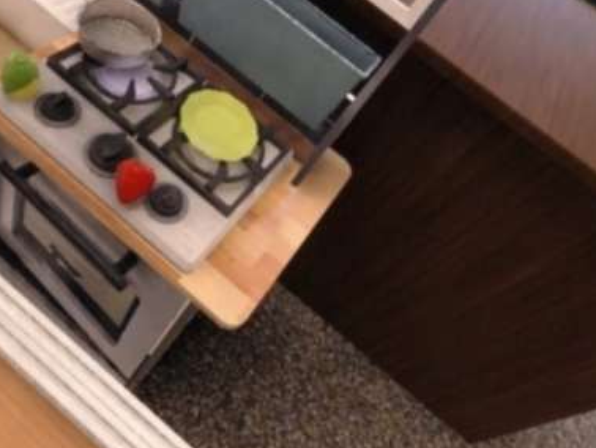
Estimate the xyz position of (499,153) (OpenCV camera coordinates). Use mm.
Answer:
(277, -101, 761)

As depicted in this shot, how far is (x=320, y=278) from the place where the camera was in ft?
3.749

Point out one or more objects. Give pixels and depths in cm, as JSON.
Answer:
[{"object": "yellow-green plate", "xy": [235, 130], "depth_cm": 62.8}, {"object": "stove knob", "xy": [104, 153], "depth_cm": 53.8}, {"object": "red strawberry", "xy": [131, 182], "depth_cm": 52.5}, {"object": "silver pot", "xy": [114, 24], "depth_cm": 62.8}]

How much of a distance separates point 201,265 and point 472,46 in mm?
475

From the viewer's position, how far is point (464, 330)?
40.52 inches

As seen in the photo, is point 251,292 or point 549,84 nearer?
point 251,292

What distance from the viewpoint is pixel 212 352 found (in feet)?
3.581

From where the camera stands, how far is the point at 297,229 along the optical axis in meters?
0.642

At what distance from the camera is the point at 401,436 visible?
1189 mm

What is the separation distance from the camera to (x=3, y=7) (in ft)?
2.209

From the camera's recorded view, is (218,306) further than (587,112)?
No

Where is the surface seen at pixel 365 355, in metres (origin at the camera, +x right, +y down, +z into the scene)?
(0.140, 0.272, 1.238)

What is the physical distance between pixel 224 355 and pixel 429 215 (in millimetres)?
489

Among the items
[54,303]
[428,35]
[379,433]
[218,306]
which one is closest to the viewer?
[218,306]

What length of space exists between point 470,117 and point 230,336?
2.114ft

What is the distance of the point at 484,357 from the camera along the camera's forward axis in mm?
1048

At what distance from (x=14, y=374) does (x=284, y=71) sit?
40.6cm

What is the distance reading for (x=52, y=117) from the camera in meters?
0.547
